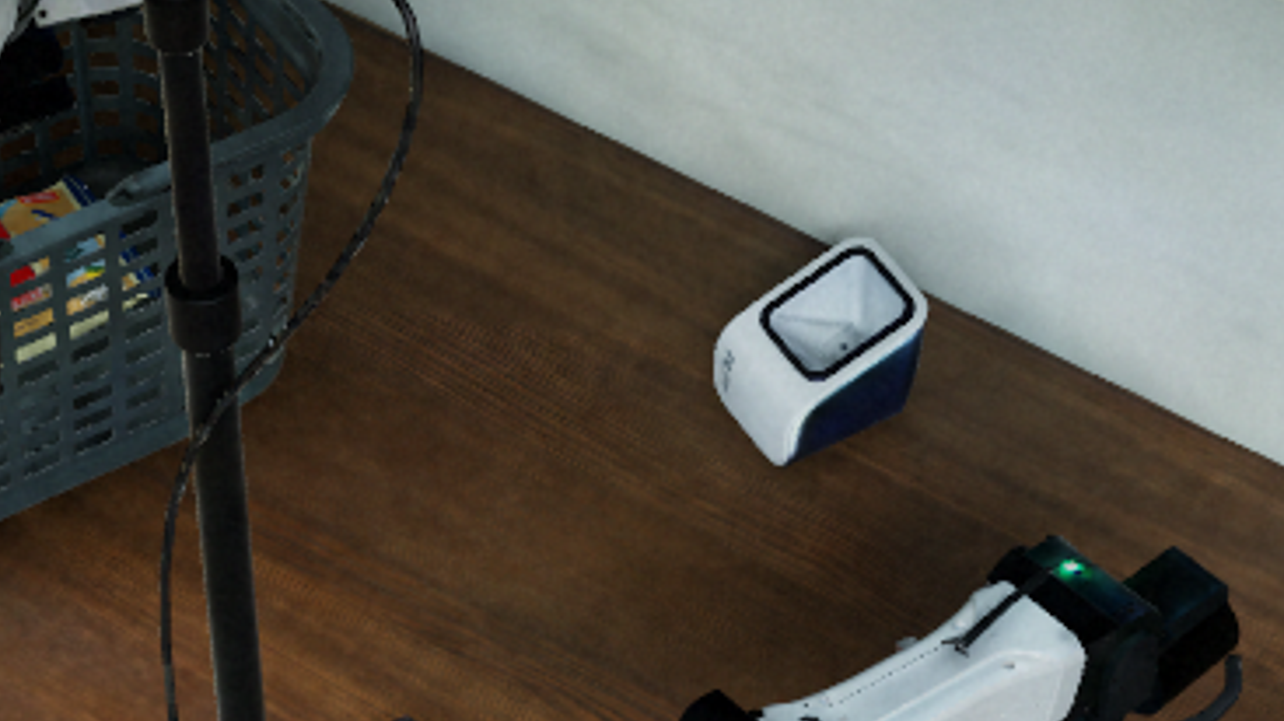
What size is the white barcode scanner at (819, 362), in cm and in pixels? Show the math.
Physical span ≈ 13.9 cm
Edges: (738, 419), (920, 292)
Span in pixels = √((920 − 738)² + (419 − 292)²) = 222 px
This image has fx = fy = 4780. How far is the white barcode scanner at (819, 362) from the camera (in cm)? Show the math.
Depth = focal length × physical span / span in pixels = 4780 × 13.9 / 222 = 299.3 cm
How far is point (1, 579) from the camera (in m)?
2.93
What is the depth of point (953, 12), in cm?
286.8
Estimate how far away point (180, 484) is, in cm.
218.5
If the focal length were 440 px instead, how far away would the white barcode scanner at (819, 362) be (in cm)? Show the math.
Depth = focal length × physical span / span in pixels = 440 × 13.9 / 222 = 27.5 cm
